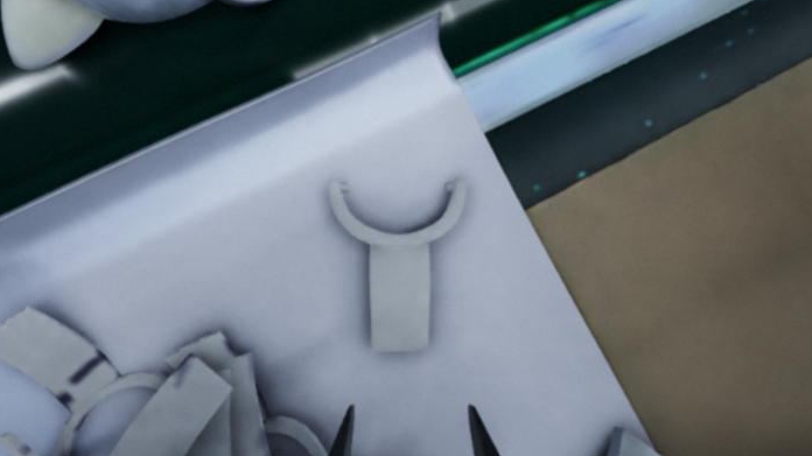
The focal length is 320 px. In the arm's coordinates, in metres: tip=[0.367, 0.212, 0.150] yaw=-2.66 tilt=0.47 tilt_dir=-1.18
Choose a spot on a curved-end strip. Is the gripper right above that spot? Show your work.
Curved-end strip: at (180, 421)
Spot straight below the gripper: (401, 340)
Gap right in the image ~ -0.095 m
Gap up in the image ~ -0.027 m
Image right, in the arm's axes = (cos(yaw), sin(yaw)) = (cos(-2.66), sin(-2.66)) = (-0.886, -0.463)
Image up, in the arm's axes = (-sin(yaw), cos(yaw)) = (0.463, -0.886)
Move = gap right * image right + gap up * image up = -0.095 * (-0.886, -0.463) + (-0.027) * (0.463, -0.886) = (0.072, 0.068) m
Target = tip + move = (0.367, 0.212) + (0.072, 0.068) = (0.439, 0.280) m
Length of the move = sqrt(0.072**2 + 0.068**2) = 0.099 m
Lined up (within 0.02 m)? 0.099 >= 0.02, so no
